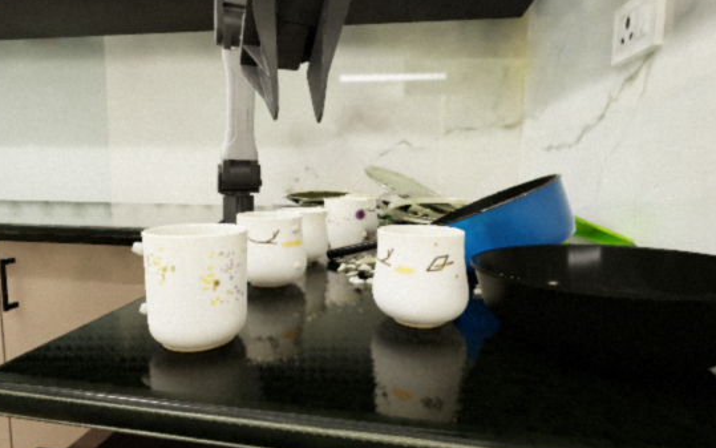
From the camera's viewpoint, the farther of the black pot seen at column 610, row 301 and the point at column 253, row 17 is the point at column 253, row 17.
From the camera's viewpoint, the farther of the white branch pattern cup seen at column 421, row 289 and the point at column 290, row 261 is the point at column 290, row 261.
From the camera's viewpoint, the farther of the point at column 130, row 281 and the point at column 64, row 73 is the point at column 64, row 73.
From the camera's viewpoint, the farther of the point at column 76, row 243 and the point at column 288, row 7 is the point at column 76, row 243.
